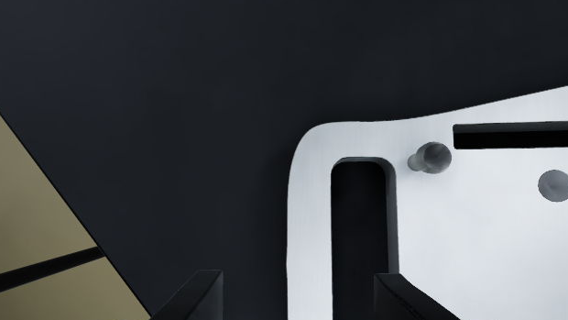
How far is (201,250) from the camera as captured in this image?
15.8cm

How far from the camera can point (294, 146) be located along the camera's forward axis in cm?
15.6

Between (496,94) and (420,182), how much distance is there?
66 millimetres

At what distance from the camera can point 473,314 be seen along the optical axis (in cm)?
11.8

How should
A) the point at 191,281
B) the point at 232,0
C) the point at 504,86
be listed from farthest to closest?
the point at 232,0 > the point at 504,86 > the point at 191,281

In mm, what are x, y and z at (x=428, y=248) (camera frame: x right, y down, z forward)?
(61, 37, 122)

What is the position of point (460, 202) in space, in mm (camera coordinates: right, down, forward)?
(75, 18, 122)

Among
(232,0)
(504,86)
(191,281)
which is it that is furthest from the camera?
(232,0)

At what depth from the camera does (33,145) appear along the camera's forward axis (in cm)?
17.9

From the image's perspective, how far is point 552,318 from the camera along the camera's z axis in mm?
114

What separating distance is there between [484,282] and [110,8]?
0.803 feet

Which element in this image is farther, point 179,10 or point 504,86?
point 179,10

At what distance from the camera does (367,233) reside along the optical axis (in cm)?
14.7

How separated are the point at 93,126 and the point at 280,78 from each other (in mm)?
115

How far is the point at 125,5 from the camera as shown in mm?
179

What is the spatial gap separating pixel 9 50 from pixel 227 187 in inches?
6.66

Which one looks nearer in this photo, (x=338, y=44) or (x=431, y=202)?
(x=431, y=202)

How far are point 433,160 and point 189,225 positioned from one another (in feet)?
0.411

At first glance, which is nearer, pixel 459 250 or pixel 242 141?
pixel 459 250

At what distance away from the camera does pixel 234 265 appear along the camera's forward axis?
0.155m

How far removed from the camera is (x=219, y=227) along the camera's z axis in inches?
6.21

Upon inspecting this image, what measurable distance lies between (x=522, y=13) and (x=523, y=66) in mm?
28

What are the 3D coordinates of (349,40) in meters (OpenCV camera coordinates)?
(0.036, -0.064, 0.157)
